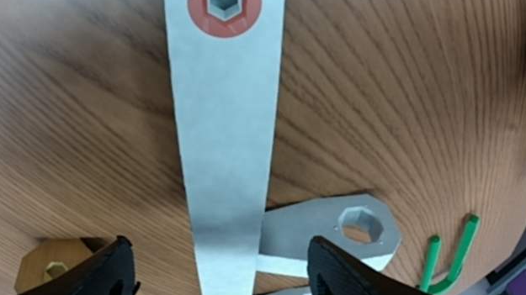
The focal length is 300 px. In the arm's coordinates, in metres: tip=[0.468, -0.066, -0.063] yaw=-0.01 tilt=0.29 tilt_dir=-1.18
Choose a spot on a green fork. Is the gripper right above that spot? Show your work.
Green fork: pixel (473, 225)
Spot straight below the gripper: (216, 231)
Offset right in the picture ≈ 0.205 m
Offset up in the picture ≈ -0.085 m
Picture right, in the arm's axes = (cos(yaw), sin(yaw)) = (cos(-0.01), sin(-0.01)) = (1.000, -0.010)
Picture up, in the arm's axes = (-sin(yaw), cos(yaw)) = (0.010, 1.000)
Move = offset right · picture right + offset up · picture up = 0.205 · (1.000, -0.010) + (-0.085) · (0.010, 1.000) = (0.204, -0.087) m
New position = tip + move = (0.468, -0.066) + (0.204, -0.087) = (0.672, -0.153) m
Length of the move = √(0.204² + (-0.087)²) = 0.222 m
Lined up (within 0.02 m)? 0.222 ≥ 0.02, so no
